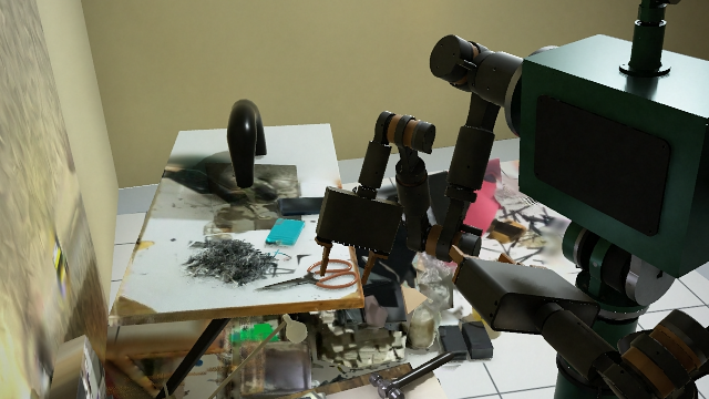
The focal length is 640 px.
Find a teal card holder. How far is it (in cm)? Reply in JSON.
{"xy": [283, 231], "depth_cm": 151.3}
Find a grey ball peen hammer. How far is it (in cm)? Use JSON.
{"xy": [383, 386], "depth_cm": 118.8}
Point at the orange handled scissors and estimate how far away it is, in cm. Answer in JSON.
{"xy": [309, 276], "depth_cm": 135.5}
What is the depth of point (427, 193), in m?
1.22
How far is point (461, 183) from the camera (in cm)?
128.9
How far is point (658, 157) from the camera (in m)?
0.84
